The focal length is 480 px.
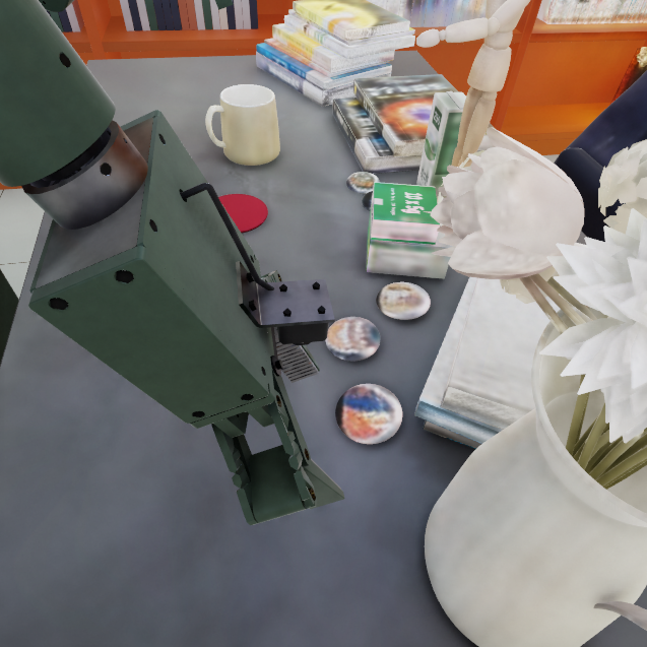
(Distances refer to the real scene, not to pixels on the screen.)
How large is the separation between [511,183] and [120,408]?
38.6 cm

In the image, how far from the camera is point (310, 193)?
68.7 cm

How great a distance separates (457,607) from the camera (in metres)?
0.31

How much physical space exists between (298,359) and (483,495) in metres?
0.15

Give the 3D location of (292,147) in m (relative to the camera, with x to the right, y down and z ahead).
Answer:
(-0.051, -0.286, 0.776)

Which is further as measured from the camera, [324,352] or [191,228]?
[324,352]

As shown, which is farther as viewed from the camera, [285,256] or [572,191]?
[285,256]

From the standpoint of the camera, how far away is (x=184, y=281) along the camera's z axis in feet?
0.52

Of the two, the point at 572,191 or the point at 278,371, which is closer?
the point at 572,191

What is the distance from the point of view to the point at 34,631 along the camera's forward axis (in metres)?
0.32

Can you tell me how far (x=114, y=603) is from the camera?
329 mm

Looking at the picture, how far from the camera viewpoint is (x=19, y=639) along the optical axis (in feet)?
1.03

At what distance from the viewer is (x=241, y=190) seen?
686 millimetres

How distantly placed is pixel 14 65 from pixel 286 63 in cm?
90.8

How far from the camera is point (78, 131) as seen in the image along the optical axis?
0.14 meters

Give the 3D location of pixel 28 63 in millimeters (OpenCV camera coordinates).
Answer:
(-76, -67, 123)

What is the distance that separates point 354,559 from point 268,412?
0.20m
